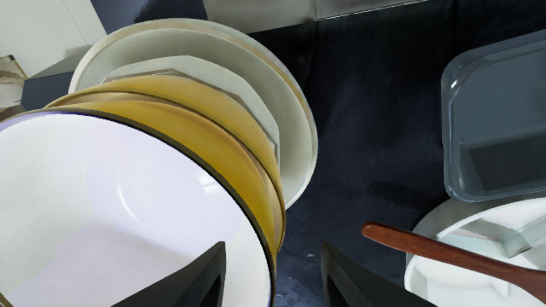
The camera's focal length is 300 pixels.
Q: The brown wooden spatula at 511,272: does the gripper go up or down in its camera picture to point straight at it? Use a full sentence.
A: Aiming the end effector at the brown wooden spatula requires, in the camera image, a move down.
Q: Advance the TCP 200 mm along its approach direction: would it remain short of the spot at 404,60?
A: No
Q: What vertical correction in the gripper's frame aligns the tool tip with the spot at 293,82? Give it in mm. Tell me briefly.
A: Move 70 mm up.
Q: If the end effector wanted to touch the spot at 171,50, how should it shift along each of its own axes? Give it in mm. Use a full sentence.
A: My fingers reach the spot at 171,50 once I move 70 mm left, 86 mm up and 104 mm forward.
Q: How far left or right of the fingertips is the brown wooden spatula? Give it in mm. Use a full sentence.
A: Measured left/right from the fingertips, the brown wooden spatula sits 213 mm right.
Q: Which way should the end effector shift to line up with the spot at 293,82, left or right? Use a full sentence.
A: The side of the gripper that the spot at 293,82 is on is the right.
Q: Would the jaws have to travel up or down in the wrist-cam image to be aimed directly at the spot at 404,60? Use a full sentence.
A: To point right at the spot at 404,60, the image-frame shift for the gripper is up.
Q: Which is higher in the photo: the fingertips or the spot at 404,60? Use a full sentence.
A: In the photo, the spot at 404,60 appears higher than the fingertips.
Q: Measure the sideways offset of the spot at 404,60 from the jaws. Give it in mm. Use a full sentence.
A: Seen from the wrist camera, the spot at 404,60 is offset from the fingertips by 93 mm right.
